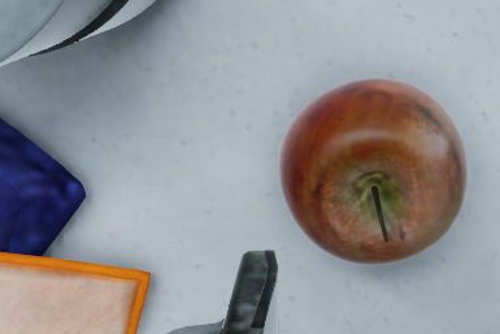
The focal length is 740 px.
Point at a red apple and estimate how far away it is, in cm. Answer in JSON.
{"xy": [370, 143], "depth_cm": 23.4}
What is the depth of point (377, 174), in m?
0.24
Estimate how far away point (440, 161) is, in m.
0.24
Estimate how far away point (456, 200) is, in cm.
24.4
